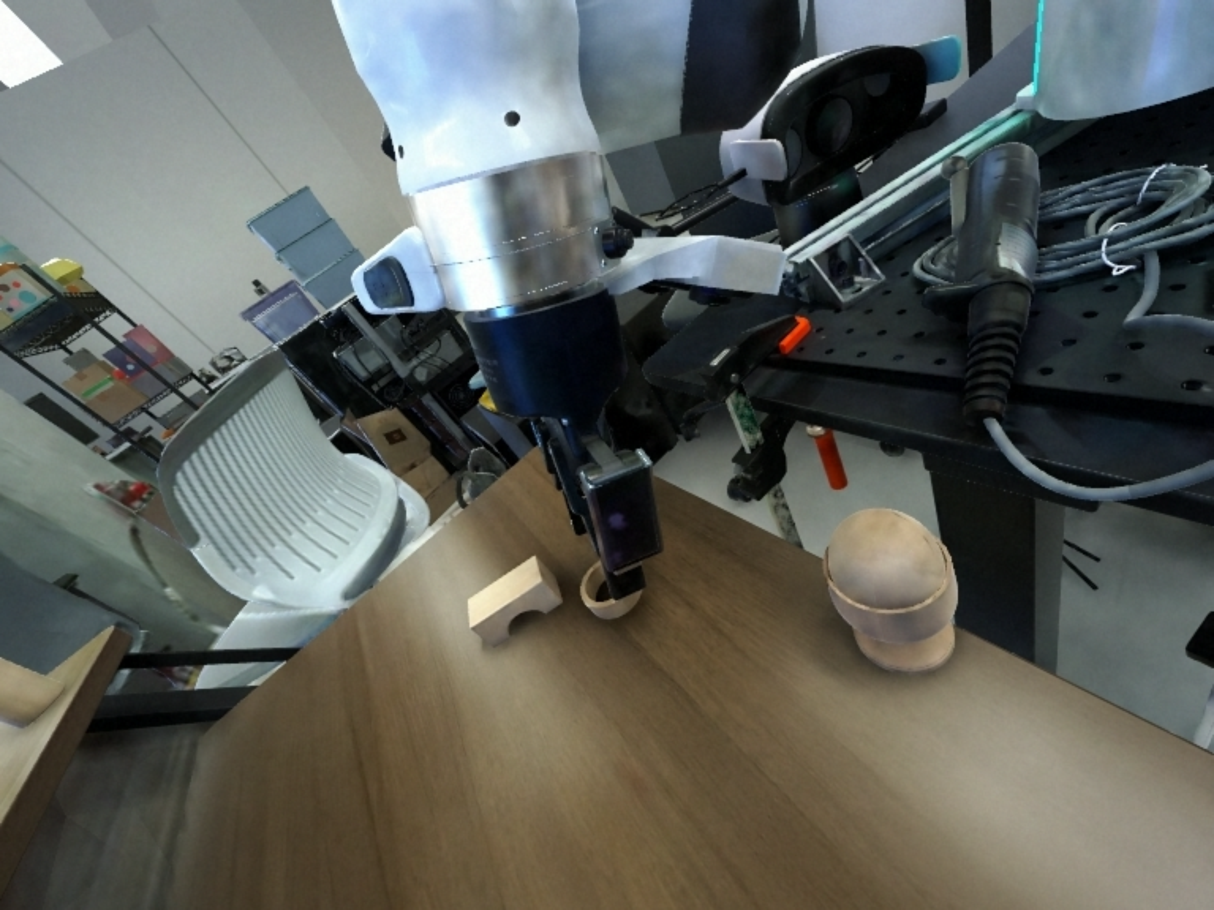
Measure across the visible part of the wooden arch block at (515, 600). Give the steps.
Real size ≈ 6.8 cm
Edges: (471, 630), (554, 575)
Size in pixels = √((554 - 471)² + (630 - 575)²) = 100 px
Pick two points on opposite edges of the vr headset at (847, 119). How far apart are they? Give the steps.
Real size ≈ 10.5 cm
Edges: (811, 60), (869, 156)
Size in pixels = √((869 - 811)² + (156 - 60)²) = 112 px
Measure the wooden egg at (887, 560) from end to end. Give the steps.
Real size ≈ 3.9 cm
Edges: (887, 508), (887, 609)
Size in pixels = 609 - 508 = 101 px
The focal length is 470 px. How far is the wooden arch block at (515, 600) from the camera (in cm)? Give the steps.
Depth = focal length × real size / size in pixels = 470 × 6.8 / 100 = 32.0 cm
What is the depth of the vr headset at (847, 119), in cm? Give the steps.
Depth = focal length × real size / size in pixels = 470 × 10.5 / 112 = 44.1 cm
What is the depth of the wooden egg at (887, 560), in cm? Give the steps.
Depth = focal length × real size / size in pixels = 470 × 3.9 / 101 = 18.1 cm
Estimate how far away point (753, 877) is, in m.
0.188
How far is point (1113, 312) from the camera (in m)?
0.257
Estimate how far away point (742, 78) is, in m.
0.210
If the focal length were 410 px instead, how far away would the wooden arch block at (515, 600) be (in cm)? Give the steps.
Depth = focal length × real size / size in pixels = 410 × 6.8 / 100 = 27.9 cm
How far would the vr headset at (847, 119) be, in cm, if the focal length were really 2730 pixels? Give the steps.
Depth = focal length × real size / size in pixels = 2730 × 10.5 / 112 = 255.9 cm
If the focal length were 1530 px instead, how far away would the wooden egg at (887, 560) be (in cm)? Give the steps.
Depth = focal length × real size / size in pixels = 1530 × 3.9 / 101 = 59.1 cm
